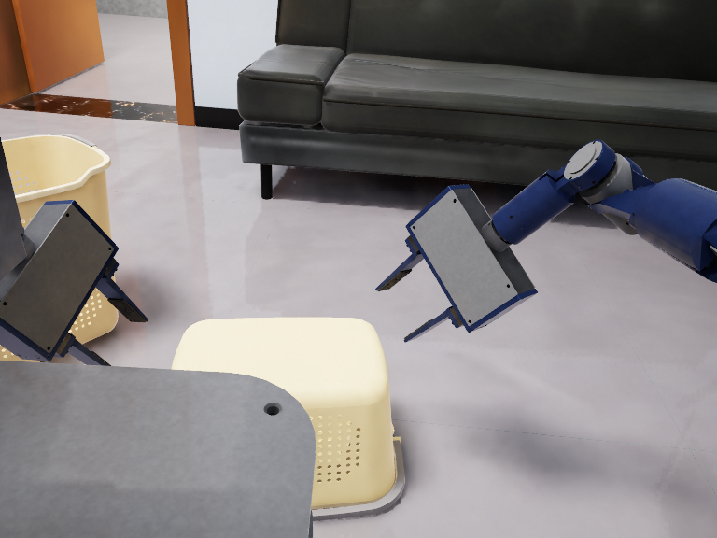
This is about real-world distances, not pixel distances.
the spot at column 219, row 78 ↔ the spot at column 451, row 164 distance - 3.6 ft
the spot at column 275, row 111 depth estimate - 4.9 ft
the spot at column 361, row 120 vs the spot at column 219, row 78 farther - the spot at column 219, row 78
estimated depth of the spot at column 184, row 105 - 7.3 ft
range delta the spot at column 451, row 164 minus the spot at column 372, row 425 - 2.6 ft
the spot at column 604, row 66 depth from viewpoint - 6.0 ft
